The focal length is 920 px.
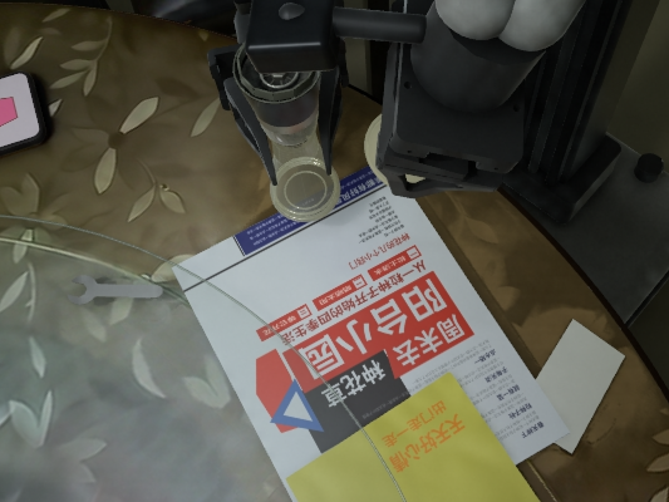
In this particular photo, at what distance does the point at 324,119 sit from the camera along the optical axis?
2.177ft

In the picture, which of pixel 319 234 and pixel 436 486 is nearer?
pixel 436 486

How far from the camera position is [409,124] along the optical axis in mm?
443

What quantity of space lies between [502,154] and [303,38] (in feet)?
0.367

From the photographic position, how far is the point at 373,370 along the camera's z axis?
2.442 feet

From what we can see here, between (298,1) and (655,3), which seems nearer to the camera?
(298,1)

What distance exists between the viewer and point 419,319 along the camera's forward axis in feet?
2.490

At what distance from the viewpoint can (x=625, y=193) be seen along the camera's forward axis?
4.692ft

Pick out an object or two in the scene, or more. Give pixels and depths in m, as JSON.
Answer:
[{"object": "silver wrench", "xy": [156, 291], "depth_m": 0.755}, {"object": "white sheet", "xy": [581, 359], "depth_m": 0.736}]

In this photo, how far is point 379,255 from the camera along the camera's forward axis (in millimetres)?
784

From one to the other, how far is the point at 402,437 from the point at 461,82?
0.367 metres

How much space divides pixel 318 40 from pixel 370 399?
1.241 ft

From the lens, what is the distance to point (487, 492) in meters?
0.699

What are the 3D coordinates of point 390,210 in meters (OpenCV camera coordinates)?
(0.049, -0.035, 0.799)

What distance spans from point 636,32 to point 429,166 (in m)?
0.721

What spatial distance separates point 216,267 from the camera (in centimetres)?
78.8

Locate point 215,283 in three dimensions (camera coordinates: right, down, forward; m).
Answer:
(-0.101, 0.027, 0.783)

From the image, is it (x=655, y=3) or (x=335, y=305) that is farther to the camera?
(x=655, y=3)
